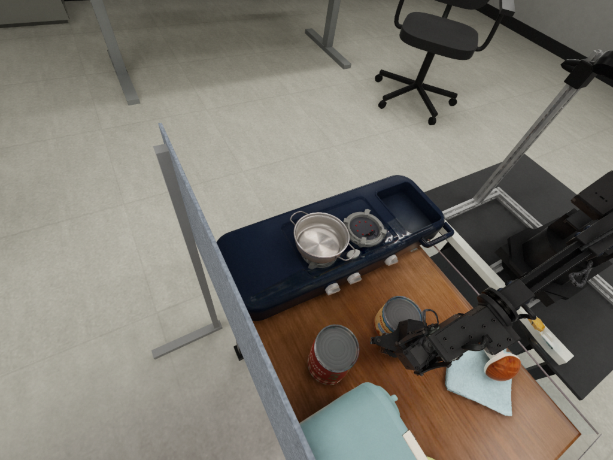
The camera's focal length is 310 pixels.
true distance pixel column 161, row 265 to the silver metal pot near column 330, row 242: 100.8 cm
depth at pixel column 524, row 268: 63.5 cm
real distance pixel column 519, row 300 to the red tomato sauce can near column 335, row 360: 24.1 cm
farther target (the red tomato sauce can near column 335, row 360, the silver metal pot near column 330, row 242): The silver metal pot
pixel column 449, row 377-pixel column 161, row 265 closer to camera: Pixel column 449, row 377
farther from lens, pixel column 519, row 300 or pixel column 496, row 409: Pixel column 496, row 409
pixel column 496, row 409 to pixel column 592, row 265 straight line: 31.8 cm
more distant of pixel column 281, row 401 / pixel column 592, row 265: Pixel column 592, row 265
